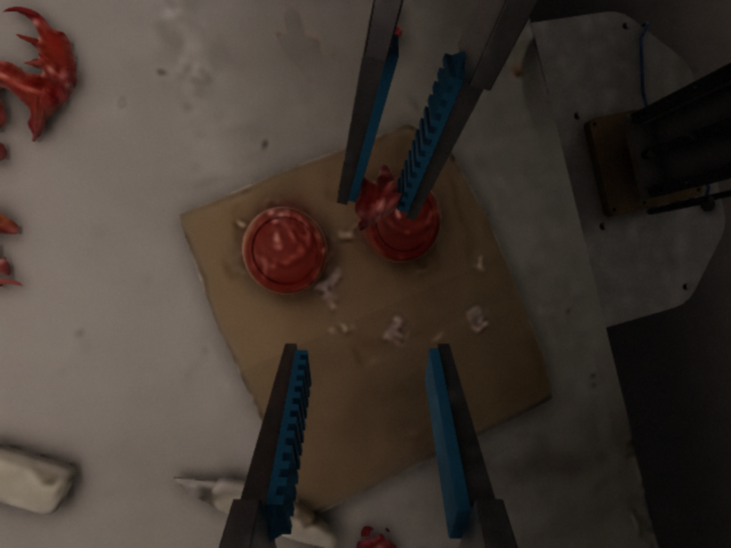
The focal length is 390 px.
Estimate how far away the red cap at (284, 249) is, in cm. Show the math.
Physical size ≈ 4.0 cm
Endpoints: (245, 230), (323, 269)
Apparent size = √((323 - 245)² + (269 - 230)²) = 87 px
Distance = focal length × physical size / apparent size = 390 × 4.0 / 87 = 17.9 cm
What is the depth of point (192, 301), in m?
0.194
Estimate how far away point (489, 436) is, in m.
0.216
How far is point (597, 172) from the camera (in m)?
0.669
